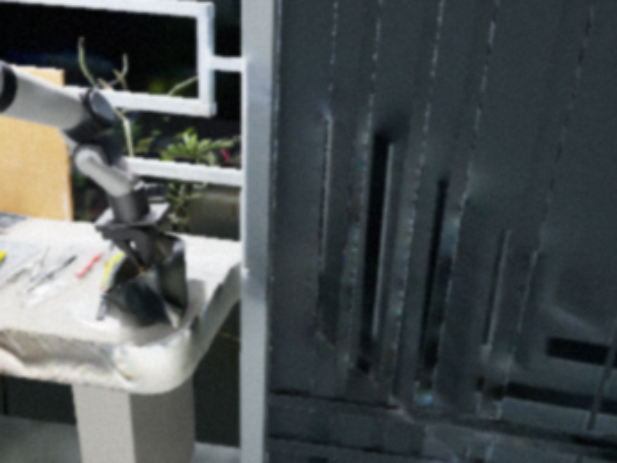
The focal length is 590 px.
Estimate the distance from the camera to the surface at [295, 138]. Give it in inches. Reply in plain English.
I'd say 40.7 inches.
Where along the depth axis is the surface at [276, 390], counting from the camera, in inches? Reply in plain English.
Approximately 49.1 inches.
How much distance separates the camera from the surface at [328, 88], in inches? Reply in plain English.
The depth is 38.9 inches.
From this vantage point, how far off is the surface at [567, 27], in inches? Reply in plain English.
35.3 inches or so.
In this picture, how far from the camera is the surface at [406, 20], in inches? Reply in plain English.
It's 36.1 inches away.
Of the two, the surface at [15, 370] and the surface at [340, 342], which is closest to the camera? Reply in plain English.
It looks like the surface at [15, 370] is nearer.
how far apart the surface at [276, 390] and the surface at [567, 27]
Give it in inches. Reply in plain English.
Estimated: 34.6 inches.
